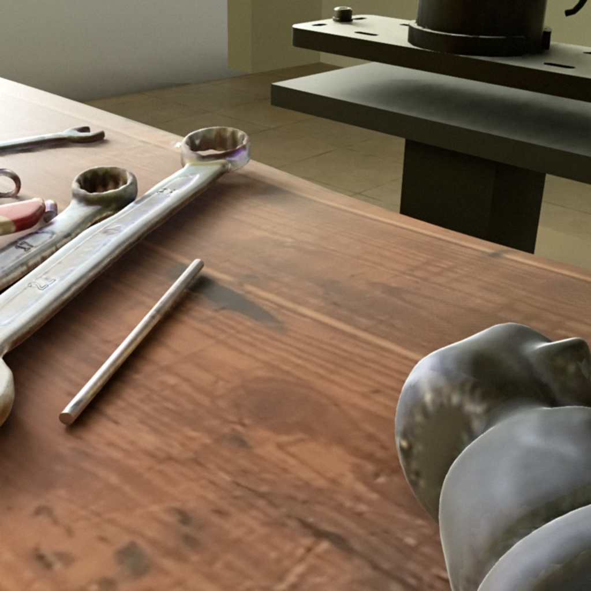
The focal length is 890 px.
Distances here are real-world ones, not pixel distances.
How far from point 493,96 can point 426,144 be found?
0.05 m

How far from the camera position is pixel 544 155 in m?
0.39

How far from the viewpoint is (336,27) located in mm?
478

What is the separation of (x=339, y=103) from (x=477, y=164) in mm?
79

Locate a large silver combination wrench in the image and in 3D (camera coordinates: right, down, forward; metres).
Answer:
(81, 258), at (-0.065, -0.011, 0.269)

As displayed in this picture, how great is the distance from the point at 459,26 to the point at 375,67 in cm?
13.2

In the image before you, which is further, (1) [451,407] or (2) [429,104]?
(2) [429,104]

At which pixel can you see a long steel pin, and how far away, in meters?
[153,317], 0.246 meters

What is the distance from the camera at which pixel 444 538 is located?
0.14 metres

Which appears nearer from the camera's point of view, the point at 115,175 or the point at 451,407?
the point at 451,407

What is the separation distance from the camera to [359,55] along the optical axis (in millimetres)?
452

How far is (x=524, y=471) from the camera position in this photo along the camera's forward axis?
12.7 centimetres

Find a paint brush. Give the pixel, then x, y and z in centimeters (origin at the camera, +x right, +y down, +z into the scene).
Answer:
(26, 219), at (-9.0, -2.5, 29.4)

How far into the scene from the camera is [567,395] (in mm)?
144

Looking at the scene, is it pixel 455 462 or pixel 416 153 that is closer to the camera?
pixel 455 462

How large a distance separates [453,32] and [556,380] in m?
0.30

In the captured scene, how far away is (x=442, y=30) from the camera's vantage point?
41.9 centimetres

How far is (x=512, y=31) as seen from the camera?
412 mm

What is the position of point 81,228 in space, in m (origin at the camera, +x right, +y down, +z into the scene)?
(-0.074, -0.023, 0.304)

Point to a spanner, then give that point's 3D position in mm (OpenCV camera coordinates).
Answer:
[74, 133], at (-104, -77, 417)

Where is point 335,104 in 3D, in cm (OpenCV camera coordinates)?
(2.1, -10.1, 46.7)
